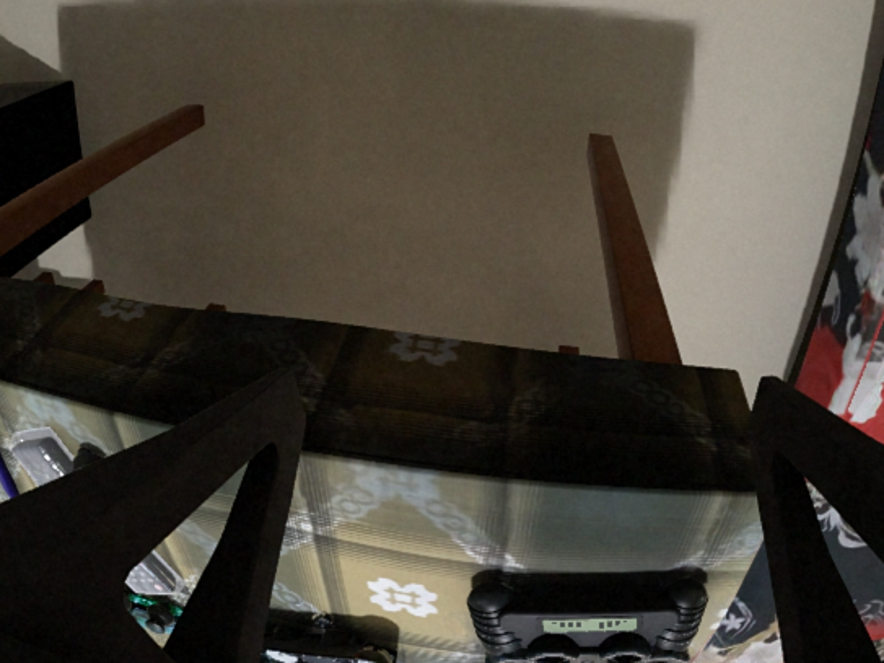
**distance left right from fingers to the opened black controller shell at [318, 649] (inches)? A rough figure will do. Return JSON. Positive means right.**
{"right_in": -7}

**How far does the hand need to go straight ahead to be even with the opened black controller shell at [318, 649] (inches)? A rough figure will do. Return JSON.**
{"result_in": 4}

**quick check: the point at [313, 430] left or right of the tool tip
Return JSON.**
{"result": "left"}

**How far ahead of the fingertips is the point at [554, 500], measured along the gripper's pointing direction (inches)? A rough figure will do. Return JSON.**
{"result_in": 6}

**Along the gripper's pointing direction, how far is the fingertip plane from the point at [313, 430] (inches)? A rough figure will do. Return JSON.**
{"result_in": 7}

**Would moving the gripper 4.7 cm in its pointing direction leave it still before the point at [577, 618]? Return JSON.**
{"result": true}

